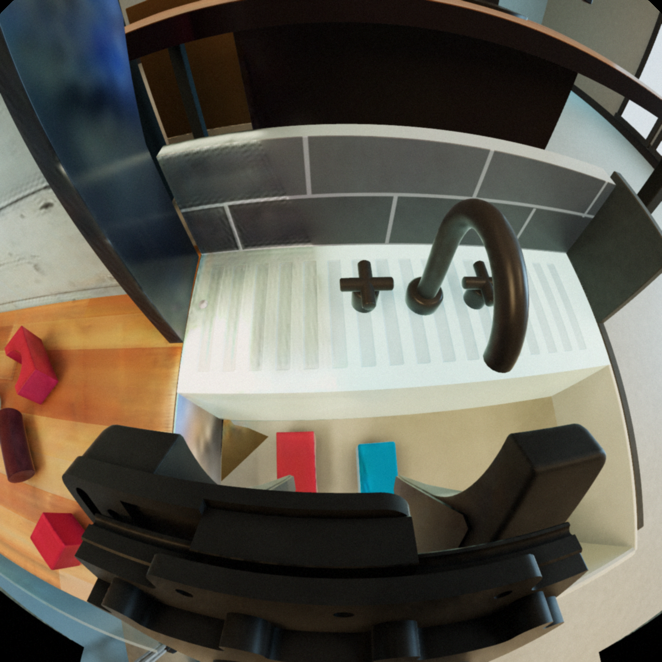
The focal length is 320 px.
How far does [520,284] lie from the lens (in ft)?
0.316

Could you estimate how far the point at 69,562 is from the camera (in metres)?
0.116

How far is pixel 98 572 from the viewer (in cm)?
3.0

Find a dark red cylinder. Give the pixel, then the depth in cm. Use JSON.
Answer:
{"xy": [12, 456], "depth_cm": 13.5}

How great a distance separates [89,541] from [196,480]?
0.026m

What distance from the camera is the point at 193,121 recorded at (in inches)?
31.41

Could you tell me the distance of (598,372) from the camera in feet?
0.673

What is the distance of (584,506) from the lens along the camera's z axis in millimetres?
198

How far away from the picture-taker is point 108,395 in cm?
18.6

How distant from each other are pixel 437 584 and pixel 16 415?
30.1cm

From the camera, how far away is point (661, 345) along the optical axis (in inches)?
30.36

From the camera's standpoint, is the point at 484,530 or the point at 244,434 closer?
the point at 484,530

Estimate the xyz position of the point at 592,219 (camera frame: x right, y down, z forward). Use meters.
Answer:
(0.233, -0.099, 0.200)

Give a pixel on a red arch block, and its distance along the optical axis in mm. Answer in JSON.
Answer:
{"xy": [28, 348], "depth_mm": 170}

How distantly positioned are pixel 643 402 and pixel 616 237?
3.367ft

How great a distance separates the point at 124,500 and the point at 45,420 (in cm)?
24.4

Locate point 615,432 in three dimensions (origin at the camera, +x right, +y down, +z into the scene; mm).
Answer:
(236, 84, 177)

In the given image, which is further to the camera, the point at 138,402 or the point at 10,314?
the point at 10,314

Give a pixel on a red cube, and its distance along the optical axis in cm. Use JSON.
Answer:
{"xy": [56, 540], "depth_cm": 11.0}
